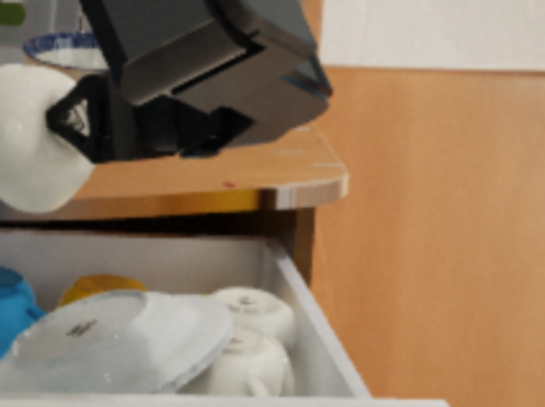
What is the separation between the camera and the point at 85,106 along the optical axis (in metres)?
3.264

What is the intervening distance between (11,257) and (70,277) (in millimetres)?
53

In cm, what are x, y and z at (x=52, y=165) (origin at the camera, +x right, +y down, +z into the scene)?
(-16.8, -2.9, 324.3)

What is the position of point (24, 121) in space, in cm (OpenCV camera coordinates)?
(-18.9, -6.2, 323.5)

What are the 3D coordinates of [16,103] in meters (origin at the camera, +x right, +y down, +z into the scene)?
(-0.195, -0.076, 3.240)

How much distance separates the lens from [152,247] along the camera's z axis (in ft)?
11.596

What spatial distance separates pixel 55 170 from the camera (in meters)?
3.245

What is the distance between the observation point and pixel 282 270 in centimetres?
348.2

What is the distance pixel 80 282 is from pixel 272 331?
0.193 m

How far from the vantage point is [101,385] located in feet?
10.599

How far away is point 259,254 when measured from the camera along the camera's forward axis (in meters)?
3.555

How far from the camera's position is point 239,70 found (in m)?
2.890

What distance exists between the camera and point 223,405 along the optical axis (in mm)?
3051

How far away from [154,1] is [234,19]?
0.055 meters

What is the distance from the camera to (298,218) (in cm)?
350.3
